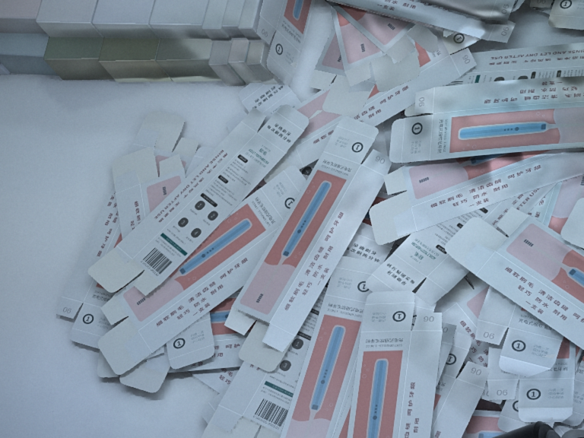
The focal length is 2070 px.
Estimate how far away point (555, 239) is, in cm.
178.7
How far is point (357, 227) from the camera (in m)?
1.89
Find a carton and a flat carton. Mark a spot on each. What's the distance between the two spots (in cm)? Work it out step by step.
Carton: pixel (122, 26), depth ≈ 204.2 cm
Flat carton: pixel (310, 227), depth ≈ 190.2 cm
Offset in the image plane ≈ 27.1 cm
Depth offset = 204.2 - 190.2 = 14.0 cm
Total distance = √(offset in the image plane² + depth offset²) = √(27.1² + 14.0²) = 30.5 cm
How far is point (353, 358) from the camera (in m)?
1.84
